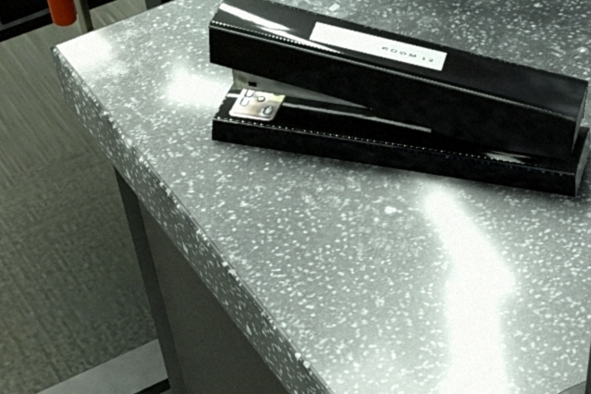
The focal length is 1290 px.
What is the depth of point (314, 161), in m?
0.575
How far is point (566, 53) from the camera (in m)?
0.617
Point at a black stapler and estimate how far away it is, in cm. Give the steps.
Pixel: (406, 83)
Endpoints: (218, 65), (580, 122)
Span in pixels = sqrt((580 - 218)^2 + (122 - 65)^2) = 366 px
Real span: about 15.8 cm
Distance from the camera = focal length * real span / span in pixels = 1290 * 15.8 / 366 = 55.7 cm
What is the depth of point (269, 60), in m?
0.547
